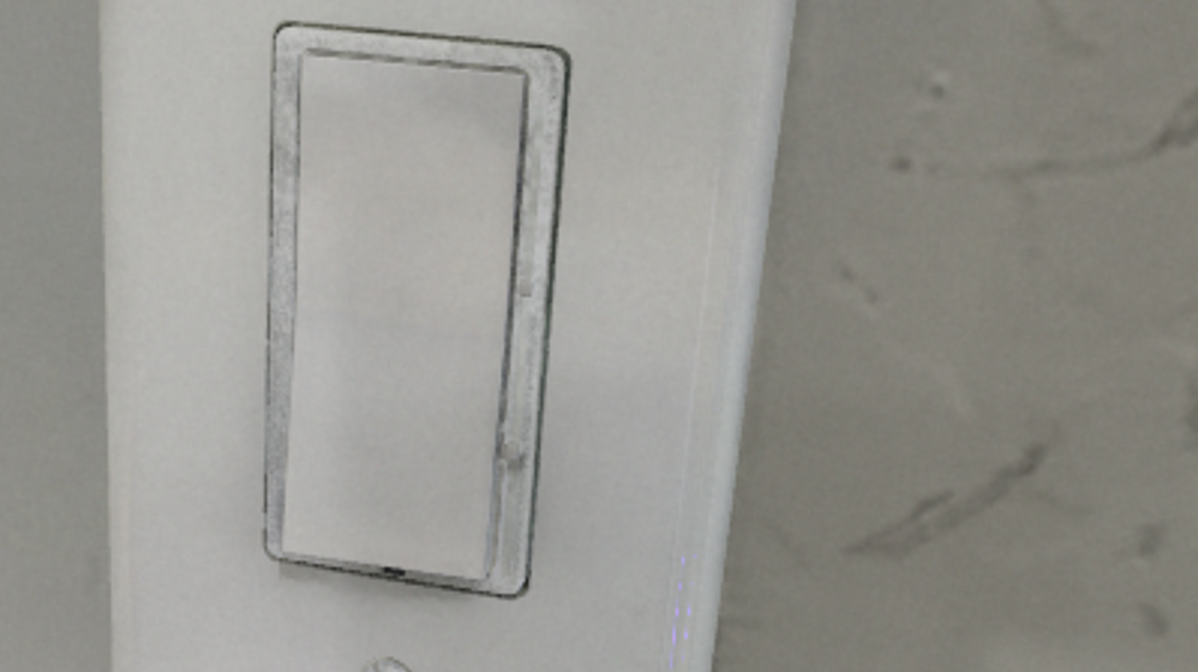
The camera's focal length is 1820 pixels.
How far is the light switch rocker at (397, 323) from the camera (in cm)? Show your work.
Physical size ≈ 6.0 cm
Opposite edges: (380, 566), (416, 60)
Size in the image = √((416 - 380)² + (566 - 60)²) = 507 px
Distance from the camera = focal length · physical size / size in the image = 1820 · 6.0 / 507 = 21.5 cm
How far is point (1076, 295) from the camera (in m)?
0.201
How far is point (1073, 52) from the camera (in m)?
0.192
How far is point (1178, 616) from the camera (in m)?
0.211
